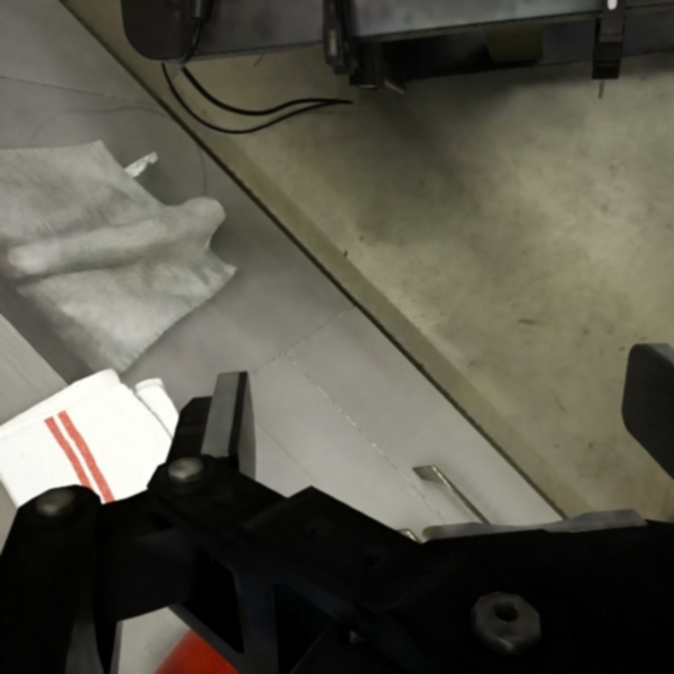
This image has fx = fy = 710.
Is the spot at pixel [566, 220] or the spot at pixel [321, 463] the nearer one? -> spot at pixel [321, 463]
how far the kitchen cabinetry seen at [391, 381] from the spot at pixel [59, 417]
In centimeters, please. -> 69.9
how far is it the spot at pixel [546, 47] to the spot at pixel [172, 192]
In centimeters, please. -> 67.8
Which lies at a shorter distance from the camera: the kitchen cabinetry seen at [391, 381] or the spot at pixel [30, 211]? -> spot at pixel [30, 211]
